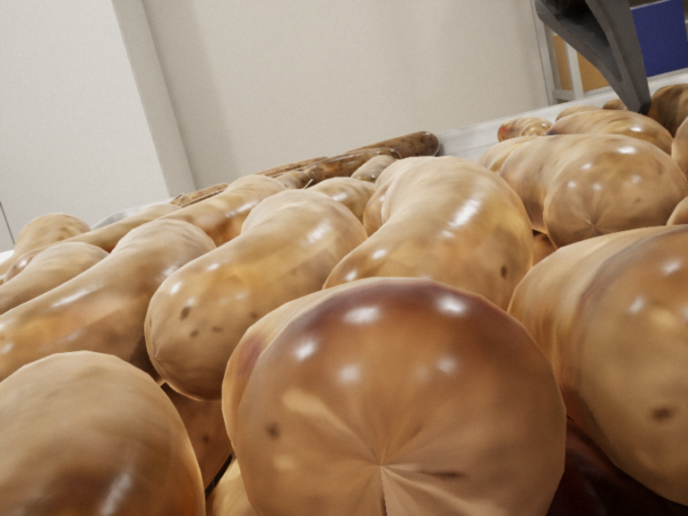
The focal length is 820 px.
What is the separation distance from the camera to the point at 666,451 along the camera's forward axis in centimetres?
7.4

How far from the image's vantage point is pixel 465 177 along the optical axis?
7.19 inches

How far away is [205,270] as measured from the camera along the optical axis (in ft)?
0.515

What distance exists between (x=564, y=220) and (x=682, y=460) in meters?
0.104

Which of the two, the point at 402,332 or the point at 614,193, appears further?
the point at 614,193

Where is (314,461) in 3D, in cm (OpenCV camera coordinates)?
(-0.2, 1.7, 6.8)

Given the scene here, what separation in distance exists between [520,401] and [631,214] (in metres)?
0.106

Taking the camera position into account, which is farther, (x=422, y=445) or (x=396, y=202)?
(x=396, y=202)

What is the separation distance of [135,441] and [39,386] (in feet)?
0.075

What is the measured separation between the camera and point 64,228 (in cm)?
32.8

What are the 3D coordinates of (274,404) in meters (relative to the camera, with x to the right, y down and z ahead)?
(-0.006, 0.013, 0.072)

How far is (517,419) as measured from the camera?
0.224ft

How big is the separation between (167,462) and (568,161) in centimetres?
12.3

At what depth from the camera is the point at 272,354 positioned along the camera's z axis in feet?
0.253

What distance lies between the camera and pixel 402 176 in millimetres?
216

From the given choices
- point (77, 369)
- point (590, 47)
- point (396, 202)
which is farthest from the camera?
point (590, 47)

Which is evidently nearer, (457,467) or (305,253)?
(457,467)

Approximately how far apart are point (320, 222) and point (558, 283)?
0.259 ft

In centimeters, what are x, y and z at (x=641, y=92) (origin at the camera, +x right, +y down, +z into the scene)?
(10.8, -6.0, 29.6)

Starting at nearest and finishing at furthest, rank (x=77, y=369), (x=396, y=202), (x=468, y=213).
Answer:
(x=77, y=369)
(x=468, y=213)
(x=396, y=202)

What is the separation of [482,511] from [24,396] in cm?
7.1

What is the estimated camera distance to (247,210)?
11.42 inches

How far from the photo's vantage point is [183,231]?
0.219 m
